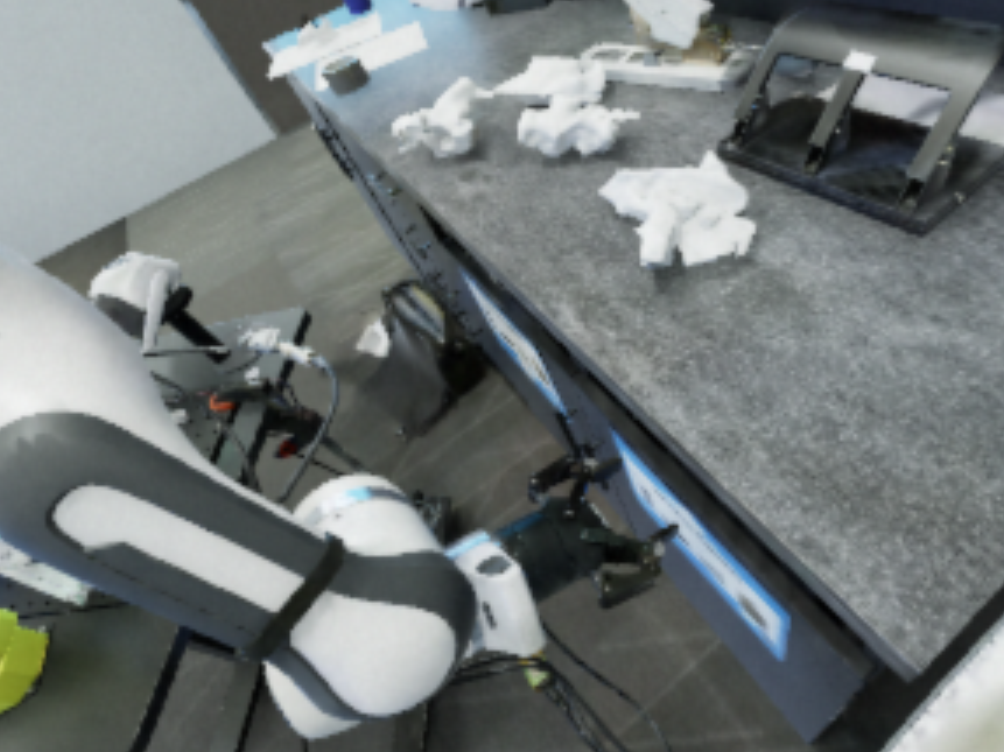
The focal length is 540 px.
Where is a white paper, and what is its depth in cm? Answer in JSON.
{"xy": [292, 61], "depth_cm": 142.4}
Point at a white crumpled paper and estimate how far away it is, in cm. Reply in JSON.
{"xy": [708, 229], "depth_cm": 55.6}
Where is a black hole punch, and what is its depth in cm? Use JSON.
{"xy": [911, 201], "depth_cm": 52.2}
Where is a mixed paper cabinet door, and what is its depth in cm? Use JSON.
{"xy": [561, 417], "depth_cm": 84.6}
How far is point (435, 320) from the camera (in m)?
1.598
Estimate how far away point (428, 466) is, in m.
1.539
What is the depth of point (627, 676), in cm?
109.7
